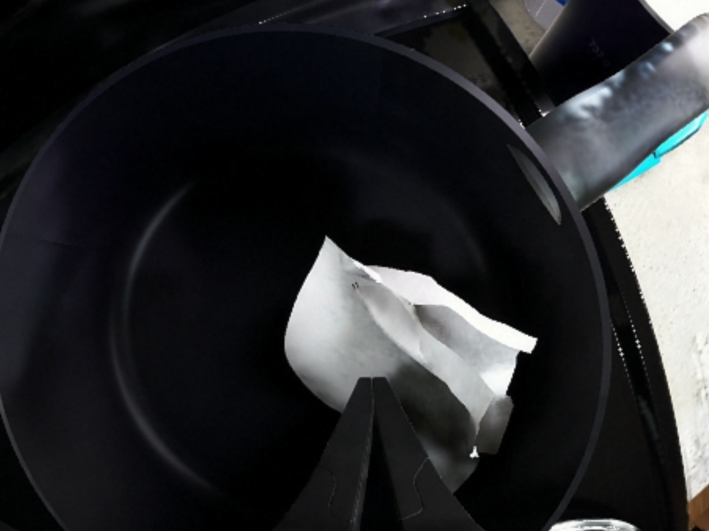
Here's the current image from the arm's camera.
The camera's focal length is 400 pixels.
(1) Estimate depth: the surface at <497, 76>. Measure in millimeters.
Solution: It's 193 millimeters away.
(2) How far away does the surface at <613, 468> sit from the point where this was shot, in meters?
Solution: Its depth is about 0.182 meters.
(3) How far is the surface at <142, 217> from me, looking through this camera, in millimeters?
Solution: I'd estimate 170 millimeters.
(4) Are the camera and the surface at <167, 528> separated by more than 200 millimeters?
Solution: No
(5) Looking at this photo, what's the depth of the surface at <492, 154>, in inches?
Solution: The camera is 4.4 inches from the surface at <492, 154>.
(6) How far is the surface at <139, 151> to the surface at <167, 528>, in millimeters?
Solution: Roughly 155 millimeters in a straight line.
